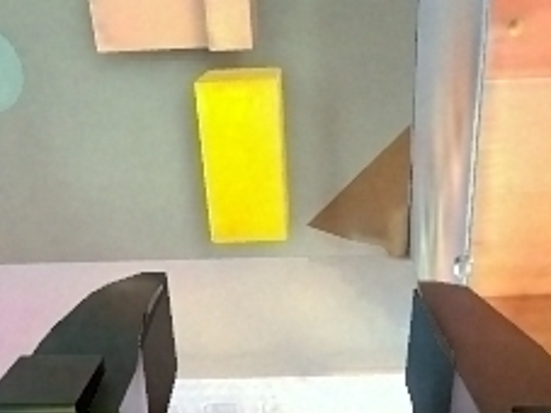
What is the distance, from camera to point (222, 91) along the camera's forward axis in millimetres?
223

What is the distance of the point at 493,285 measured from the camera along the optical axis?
0.574 feet

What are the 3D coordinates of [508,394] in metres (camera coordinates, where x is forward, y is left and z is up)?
(0.082, -0.032, -0.026)

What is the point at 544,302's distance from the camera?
176 millimetres

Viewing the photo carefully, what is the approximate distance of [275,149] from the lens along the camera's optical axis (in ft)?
0.750

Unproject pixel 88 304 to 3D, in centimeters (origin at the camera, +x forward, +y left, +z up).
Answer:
(10.9, 3.2, -1.7)

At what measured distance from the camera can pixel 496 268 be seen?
17.3 cm

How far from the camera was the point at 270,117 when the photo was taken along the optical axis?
0.225m

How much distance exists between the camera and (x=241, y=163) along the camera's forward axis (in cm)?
23.1

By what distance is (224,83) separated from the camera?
22.2cm
